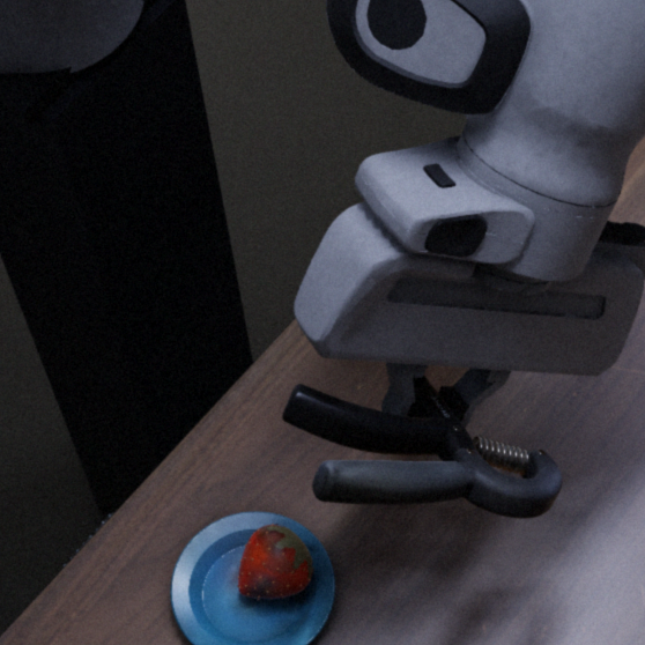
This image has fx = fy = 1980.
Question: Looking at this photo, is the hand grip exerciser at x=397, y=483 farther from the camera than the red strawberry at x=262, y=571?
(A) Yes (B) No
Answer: B

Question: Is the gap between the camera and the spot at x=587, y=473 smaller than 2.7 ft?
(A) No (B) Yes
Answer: A

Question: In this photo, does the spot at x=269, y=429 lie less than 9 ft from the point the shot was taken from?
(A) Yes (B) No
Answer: A

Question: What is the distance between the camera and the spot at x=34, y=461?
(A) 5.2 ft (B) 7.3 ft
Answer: B

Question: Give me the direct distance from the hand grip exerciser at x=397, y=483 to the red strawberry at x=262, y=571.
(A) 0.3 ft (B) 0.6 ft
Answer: B

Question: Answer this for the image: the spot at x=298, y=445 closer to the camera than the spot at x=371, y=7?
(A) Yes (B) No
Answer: B

